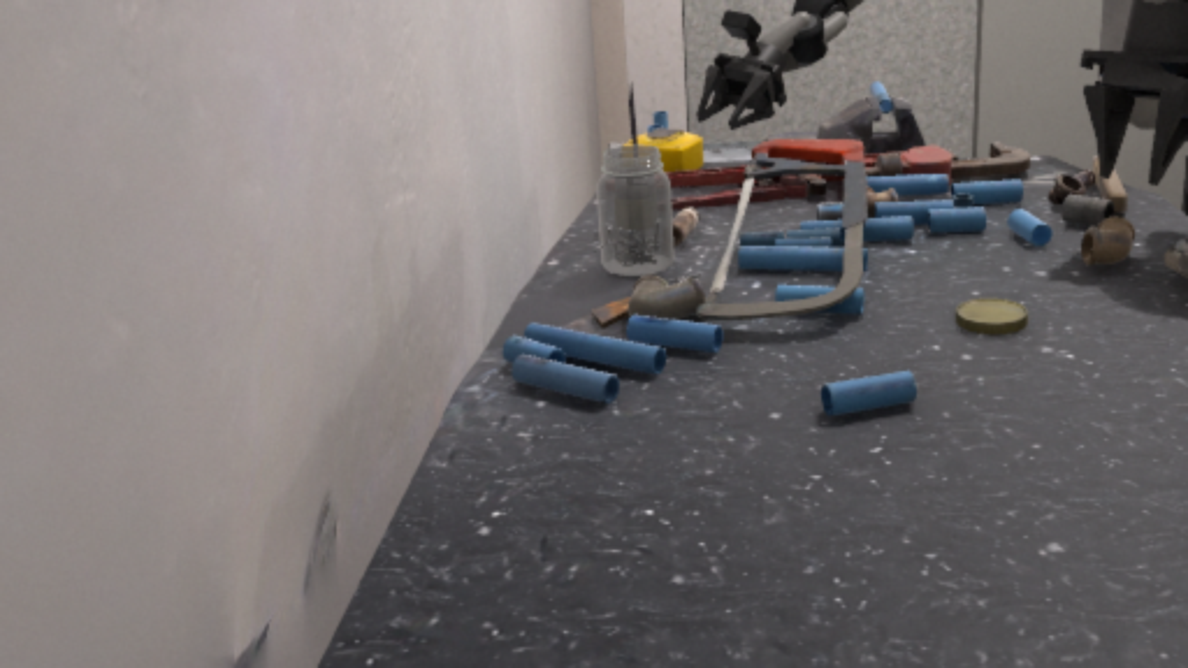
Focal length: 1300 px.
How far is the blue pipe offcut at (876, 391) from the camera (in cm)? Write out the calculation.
Physical size ≈ 6.3 cm
Edge pixels: (821, 400), (916, 385)
Apparent size = √((916 - 821)² + (400 - 385)²) = 96 px
Distance from the camera = focal length × physical size / apparent size = 1300 × 6.3 / 96 = 85.3 cm
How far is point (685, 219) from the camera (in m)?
1.244
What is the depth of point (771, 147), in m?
1.428
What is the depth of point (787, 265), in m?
1.138
